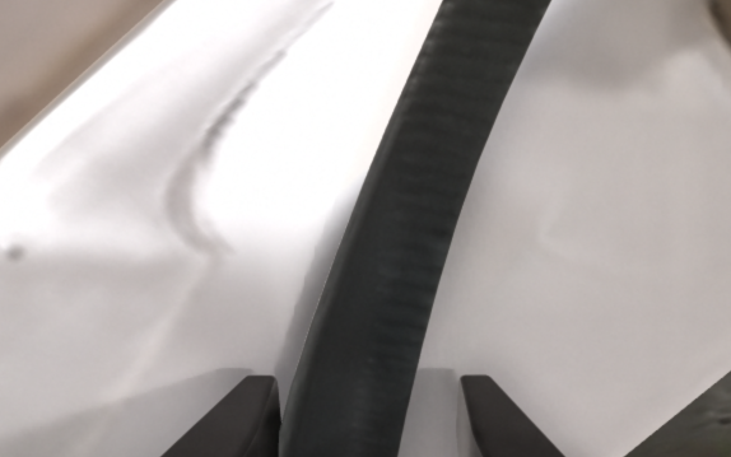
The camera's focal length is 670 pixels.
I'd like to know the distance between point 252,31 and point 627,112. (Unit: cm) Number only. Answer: 5.5
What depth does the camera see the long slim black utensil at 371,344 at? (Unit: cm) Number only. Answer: 9.1
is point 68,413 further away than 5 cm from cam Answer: yes
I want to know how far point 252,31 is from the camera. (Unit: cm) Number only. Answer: 9.6
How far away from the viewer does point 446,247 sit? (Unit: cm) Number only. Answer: 9.0
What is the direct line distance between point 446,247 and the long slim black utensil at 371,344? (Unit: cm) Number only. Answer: 1.7
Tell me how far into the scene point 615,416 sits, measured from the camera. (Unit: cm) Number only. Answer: 9.7
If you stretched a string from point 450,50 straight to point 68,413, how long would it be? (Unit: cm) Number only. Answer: 7.6
